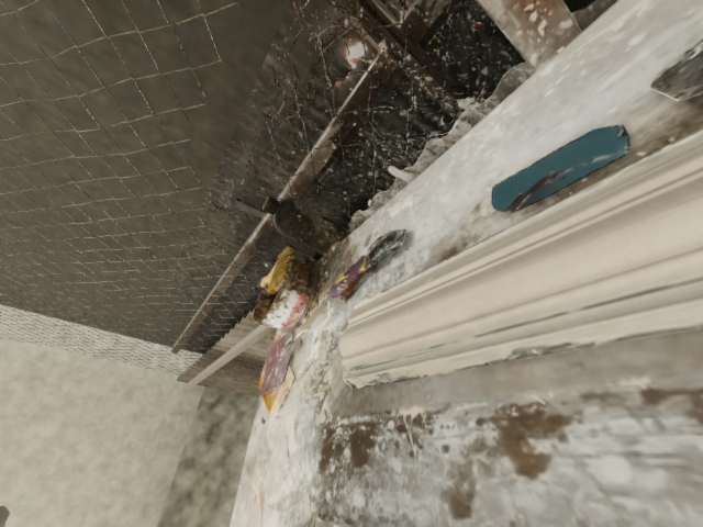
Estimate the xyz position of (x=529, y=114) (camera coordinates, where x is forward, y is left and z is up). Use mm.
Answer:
(317, -186, 155)

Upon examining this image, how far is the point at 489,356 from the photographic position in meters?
0.239

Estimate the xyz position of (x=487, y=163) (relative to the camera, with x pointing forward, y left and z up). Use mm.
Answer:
(342, -153, 113)

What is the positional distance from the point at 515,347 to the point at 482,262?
7.6 cm

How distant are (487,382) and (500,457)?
0.050 metres

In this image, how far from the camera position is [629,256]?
175 millimetres

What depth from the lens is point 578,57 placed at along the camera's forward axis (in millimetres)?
294

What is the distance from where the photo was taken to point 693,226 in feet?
0.513

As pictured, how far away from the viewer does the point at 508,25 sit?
1.022 feet

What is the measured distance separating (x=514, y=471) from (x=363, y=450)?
0.166 meters

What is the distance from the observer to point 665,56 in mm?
227

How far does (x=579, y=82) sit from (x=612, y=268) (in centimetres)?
20.5

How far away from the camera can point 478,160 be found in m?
0.356

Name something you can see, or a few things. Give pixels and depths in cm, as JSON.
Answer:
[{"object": "mauve plastic scraper", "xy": [283, 355], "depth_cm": 59.3}, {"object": "blue scraper blade", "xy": [535, 187], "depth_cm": 27.2}, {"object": "black grimy bottle", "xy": [311, 221], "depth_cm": 59.5}, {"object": "paint brush", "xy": [287, 256], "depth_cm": 57.0}, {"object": "white molding", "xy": [473, 309], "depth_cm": 25.0}, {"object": "purple handled scraper", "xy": [352, 275], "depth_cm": 45.8}]

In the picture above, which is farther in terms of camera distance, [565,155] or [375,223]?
[375,223]

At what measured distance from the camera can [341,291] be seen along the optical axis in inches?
18.58

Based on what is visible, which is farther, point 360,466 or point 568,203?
point 360,466
